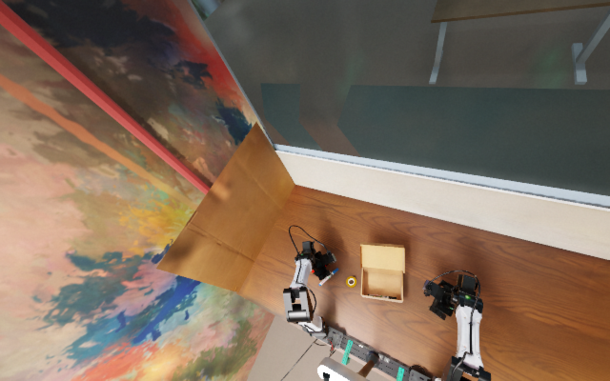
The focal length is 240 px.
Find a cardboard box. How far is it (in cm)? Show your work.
Pixel: (391, 262)
Edge pixels: (362, 272), (405, 272)
Span in pixels = 405 - 362 = 43 px
Real span ≈ 22.4 cm
Distance = focal length × real span / span in pixels = 240 × 22.4 / 43 = 125.0 cm
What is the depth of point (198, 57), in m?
0.930
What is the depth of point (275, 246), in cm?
152.8
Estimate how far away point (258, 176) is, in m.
1.367
